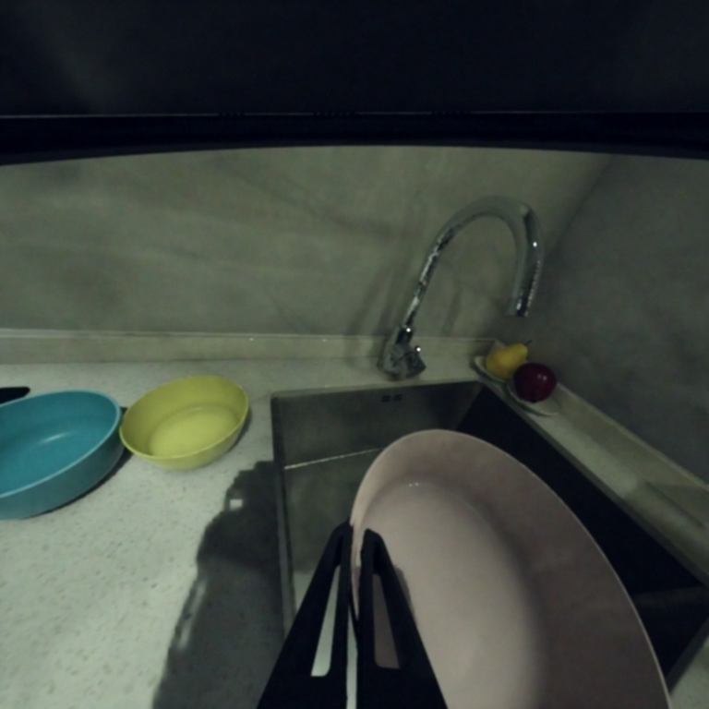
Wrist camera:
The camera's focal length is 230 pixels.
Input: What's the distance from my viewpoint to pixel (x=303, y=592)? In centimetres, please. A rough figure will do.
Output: approx. 34 cm
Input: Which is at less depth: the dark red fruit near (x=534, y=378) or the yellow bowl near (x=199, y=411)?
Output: the yellow bowl
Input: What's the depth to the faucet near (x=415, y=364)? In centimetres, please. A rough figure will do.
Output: approx. 40 cm
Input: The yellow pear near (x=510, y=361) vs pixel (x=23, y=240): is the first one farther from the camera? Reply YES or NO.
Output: YES
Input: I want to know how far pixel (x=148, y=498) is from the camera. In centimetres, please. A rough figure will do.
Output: approx. 23 cm
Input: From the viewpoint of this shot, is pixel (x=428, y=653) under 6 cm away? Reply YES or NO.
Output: NO
